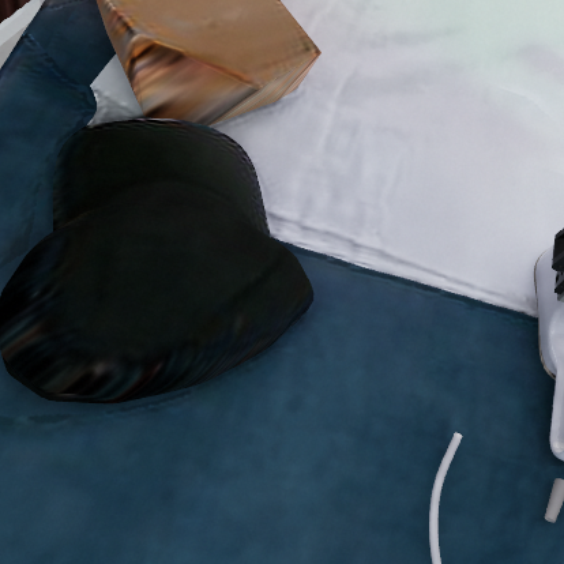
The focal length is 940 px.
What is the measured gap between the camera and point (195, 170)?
2.383ft

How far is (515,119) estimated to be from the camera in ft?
2.717

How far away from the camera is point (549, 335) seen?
72.3 centimetres

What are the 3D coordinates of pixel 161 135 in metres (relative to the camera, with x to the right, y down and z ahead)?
(-0.093, -0.115, 0.747)

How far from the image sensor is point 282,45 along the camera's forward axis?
755mm

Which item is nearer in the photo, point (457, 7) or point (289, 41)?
point (289, 41)

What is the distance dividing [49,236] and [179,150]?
0.418ft

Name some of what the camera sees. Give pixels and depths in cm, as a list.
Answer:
- black cap (158, 194): 70.1 cm
- brown box (220, 23): 75.3 cm

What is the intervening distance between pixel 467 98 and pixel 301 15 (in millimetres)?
167

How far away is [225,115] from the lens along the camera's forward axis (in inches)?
30.25

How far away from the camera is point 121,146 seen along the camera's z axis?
737 millimetres

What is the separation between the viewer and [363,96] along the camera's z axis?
32.03 inches

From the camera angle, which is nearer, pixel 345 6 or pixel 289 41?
pixel 289 41

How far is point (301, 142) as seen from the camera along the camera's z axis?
785 mm

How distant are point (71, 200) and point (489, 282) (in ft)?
1.083

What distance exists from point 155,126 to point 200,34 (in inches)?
3.15

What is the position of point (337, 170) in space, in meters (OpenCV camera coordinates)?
(0.046, -0.093, 0.778)

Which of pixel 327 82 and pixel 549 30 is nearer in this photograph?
pixel 327 82
